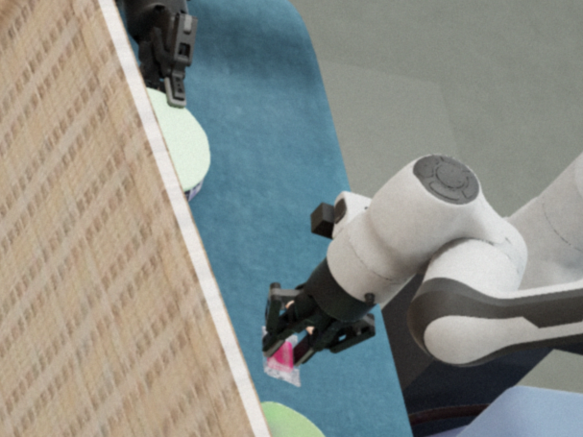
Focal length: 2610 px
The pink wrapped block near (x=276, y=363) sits 290 cm from the camera.
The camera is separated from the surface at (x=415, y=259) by 272 cm.
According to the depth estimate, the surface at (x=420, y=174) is 268 cm from the camera.
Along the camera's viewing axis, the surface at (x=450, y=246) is 271 cm out.
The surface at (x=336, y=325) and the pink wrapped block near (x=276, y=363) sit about 10 cm from each other.
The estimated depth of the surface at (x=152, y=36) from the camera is 304 cm.
